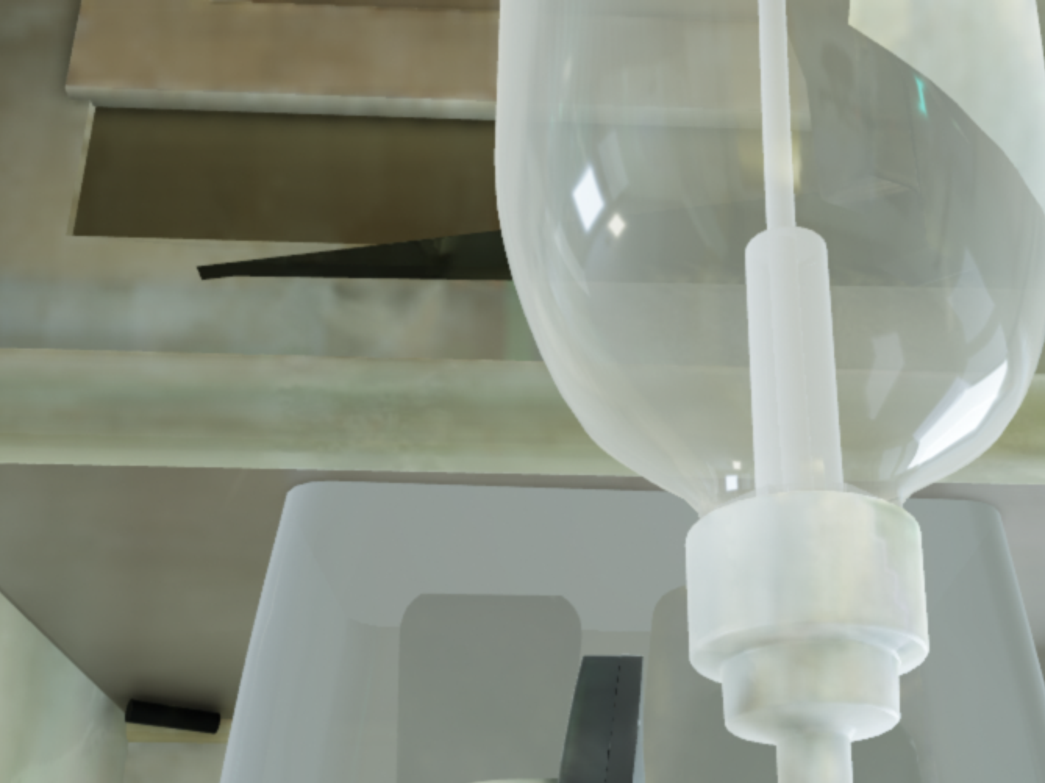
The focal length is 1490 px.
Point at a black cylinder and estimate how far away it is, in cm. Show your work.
Position in the image: (147, 718)
Edges: (126, 710), (219, 723)
Span in the image = √((219 − 126)² + (723 − 710)²) = 94 px
Physical span ≈ 6.6 cm
Distance from the camera = focal length × physical span ÷ span in the image = 1490 × 6.6 ÷ 94 = 104.6 cm
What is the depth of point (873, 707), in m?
0.169
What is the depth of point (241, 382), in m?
0.654
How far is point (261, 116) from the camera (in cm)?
76.0
